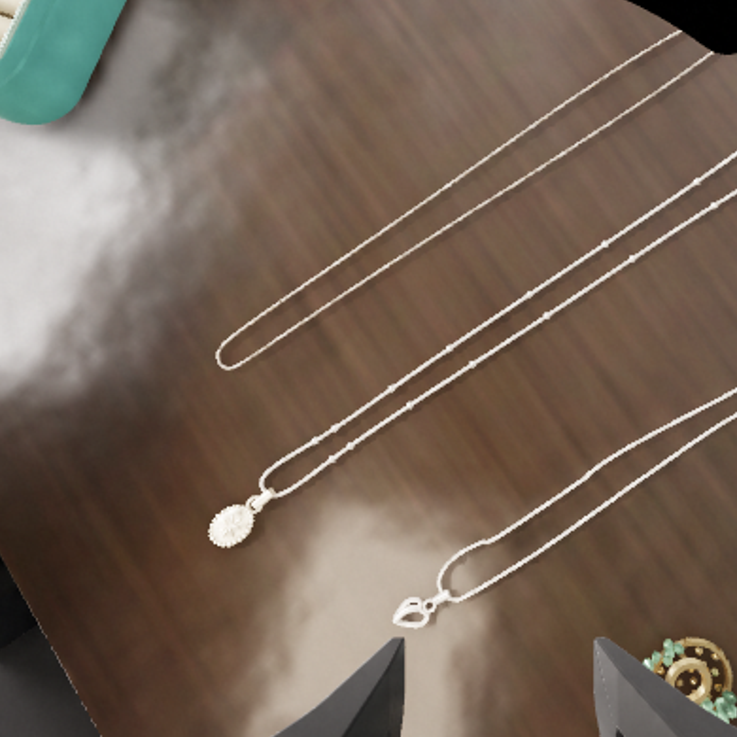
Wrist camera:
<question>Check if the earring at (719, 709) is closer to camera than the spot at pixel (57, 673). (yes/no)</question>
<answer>Yes.</answer>
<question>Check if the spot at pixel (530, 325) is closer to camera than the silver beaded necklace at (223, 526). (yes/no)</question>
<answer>Yes.</answer>
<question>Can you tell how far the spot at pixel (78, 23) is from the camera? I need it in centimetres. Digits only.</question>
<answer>17.0</answer>
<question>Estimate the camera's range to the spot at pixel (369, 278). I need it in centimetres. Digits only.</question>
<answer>16.3</answer>
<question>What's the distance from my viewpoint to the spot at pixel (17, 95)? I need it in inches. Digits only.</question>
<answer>6.8</answer>
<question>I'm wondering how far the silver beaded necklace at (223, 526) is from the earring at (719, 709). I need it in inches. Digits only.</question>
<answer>6.9</answer>
